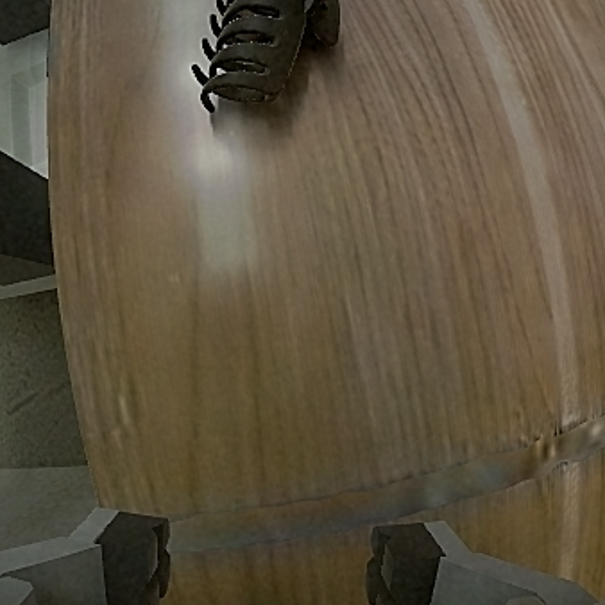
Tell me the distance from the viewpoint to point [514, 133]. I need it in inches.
7.4in

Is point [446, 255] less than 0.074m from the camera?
No

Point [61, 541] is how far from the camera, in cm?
6.1cm

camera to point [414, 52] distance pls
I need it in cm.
18.7cm

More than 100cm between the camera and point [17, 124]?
No

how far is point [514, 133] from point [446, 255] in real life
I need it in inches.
2.8in

